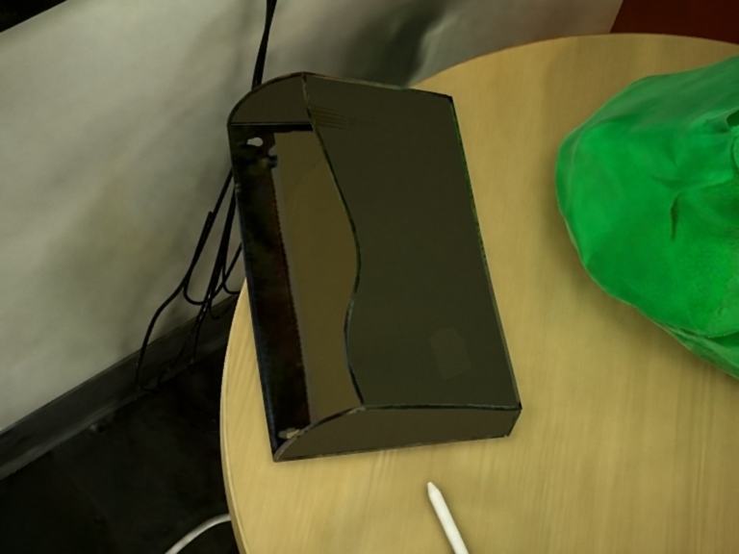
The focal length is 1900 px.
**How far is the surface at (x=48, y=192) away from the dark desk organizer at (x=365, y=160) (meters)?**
~0.39 m

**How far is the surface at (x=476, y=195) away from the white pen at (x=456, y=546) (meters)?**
~0.37 m

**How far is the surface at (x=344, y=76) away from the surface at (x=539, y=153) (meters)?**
~0.41 m

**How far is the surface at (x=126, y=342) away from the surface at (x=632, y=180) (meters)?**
~0.92 m

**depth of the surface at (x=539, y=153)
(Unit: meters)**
~1.84 m

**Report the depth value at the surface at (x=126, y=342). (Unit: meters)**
~2.34 m

